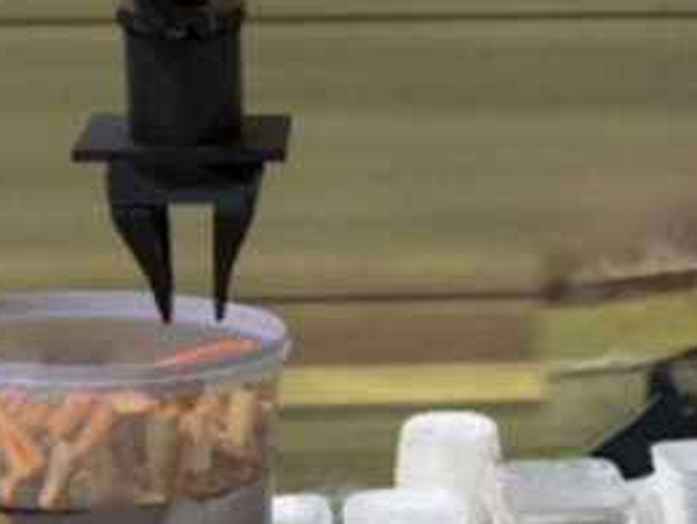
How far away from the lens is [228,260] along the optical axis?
0.808 metres

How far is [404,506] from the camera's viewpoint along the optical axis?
99.2cm

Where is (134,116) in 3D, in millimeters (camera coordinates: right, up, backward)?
(-104, 71, -785)

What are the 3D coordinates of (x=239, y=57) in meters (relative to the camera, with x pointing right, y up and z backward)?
(-0.053, 0.100, -0.785)

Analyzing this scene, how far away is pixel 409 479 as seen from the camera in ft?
3.402

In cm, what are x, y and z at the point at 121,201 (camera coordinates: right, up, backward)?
(-11.0, 2.9, -78.5)

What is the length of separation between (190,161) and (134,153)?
0.027 meters

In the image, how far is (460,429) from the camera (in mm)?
1028

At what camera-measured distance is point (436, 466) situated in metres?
1.025

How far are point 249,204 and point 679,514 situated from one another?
1.035 ft

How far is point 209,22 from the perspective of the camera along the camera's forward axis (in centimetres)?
75.1

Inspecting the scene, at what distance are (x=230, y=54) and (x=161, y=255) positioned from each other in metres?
0.110

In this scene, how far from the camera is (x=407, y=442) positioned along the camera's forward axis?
1.039m

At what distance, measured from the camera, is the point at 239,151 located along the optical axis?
2.543 feet

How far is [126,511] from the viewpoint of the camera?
2.498 feet

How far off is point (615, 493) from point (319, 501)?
19.8cm

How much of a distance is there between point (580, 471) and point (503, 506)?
0.089 metres

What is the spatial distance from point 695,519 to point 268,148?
1.077ft
